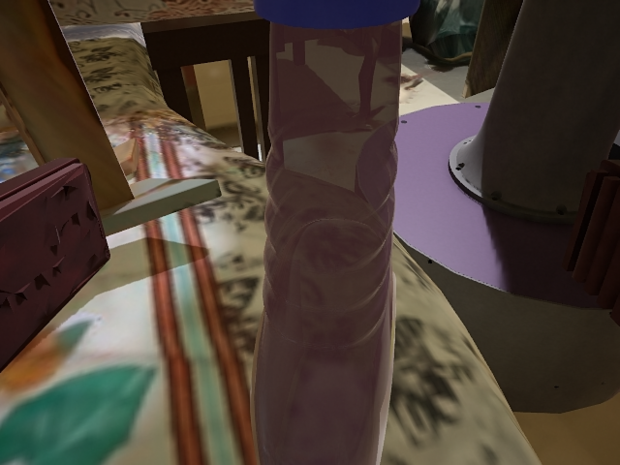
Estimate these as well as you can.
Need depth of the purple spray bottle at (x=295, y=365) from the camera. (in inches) I'd estimate 4.2in.
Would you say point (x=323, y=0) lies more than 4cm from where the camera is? Yes.
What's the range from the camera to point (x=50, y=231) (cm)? It's roughly 6.7cm from the lens.
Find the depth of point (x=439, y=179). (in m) Estimated at 0.663m.
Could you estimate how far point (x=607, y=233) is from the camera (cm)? Maybe 6.8cm.
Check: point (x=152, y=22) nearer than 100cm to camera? Yes.
